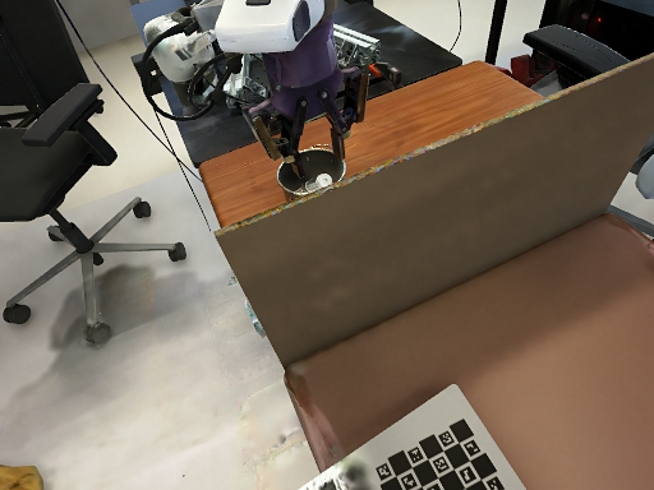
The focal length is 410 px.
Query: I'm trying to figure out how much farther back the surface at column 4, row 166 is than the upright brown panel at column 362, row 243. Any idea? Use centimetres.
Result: Behind the upright brown panel at column 362, row 243, at a greater camera distance, sits the surface at column 4, row 166, by 77.1 cm.
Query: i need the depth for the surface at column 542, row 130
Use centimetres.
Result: The surface at column 542, row 130 has a depth from the camera of 45.3 cm.
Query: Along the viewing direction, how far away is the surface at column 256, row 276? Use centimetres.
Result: The image puts the surface at column 256, row 276 at a depth of 41.9 cm.
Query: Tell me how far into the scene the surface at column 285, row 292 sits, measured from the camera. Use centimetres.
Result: The surface at column 285, row 292 has a depth from the camera of 46.1 cm.
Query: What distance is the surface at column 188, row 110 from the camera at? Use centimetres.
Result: Seen from the camera, the surface at column 188, row 110 lies at a depth of 87.5 cm.
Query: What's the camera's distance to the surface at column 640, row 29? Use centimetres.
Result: The distance from the camera to the surface at column 640, row 29 is 153.7 cm.
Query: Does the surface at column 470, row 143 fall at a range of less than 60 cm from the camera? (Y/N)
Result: Y
